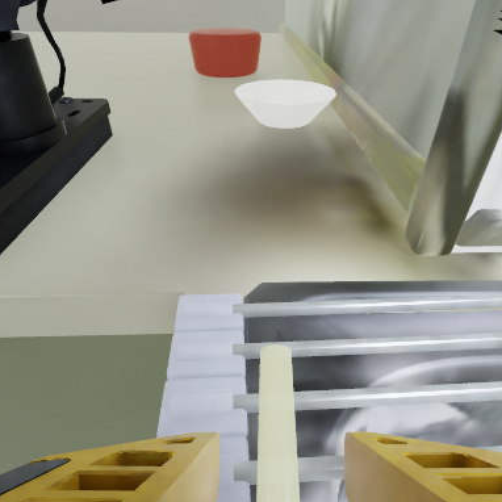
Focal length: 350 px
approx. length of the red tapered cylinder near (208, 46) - 3.9 inches.
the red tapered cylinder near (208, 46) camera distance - 19.2 inches.
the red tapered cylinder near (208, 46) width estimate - 2.8 inches.
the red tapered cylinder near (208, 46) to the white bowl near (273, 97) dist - 7.1 inches.
